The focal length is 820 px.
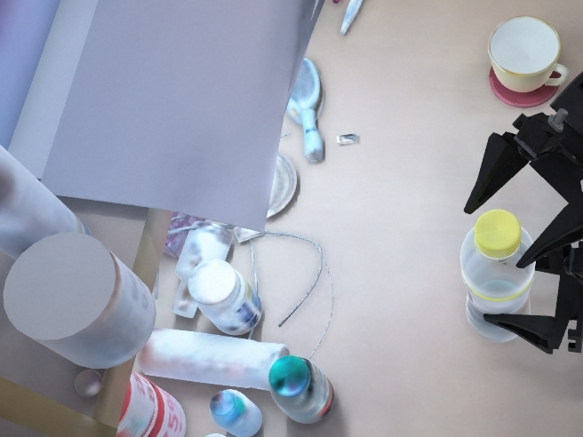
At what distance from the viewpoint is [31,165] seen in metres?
0.575

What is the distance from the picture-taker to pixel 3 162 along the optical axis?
455 mm

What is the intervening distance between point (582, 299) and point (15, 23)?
0.546 metres

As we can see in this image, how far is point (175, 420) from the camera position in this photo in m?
0.936

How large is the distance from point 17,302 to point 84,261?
4.2cm

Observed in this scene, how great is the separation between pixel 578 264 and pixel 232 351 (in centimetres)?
40.4

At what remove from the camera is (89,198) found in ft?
1.814

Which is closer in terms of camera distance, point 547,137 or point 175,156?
point 175,156

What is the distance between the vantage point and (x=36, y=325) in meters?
0.462

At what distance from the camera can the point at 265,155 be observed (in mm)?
553

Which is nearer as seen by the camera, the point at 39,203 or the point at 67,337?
the point at 67,337

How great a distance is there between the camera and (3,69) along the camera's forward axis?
22.66 inches

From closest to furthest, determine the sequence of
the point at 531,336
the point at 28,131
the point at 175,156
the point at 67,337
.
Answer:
1. the point at 67,337
2. the point at 175,156
3. the point at 28,131
4. the point at 531,336

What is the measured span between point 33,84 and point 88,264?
0.622 ft

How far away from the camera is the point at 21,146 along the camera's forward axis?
58.4cm

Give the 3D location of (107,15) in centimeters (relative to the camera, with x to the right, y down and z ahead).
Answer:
(-12.9, -14.4, 61.7)

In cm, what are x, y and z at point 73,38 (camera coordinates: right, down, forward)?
(-15.2, -12.7, 61.6)

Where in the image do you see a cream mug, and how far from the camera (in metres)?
[520, 40], 1.052 metres
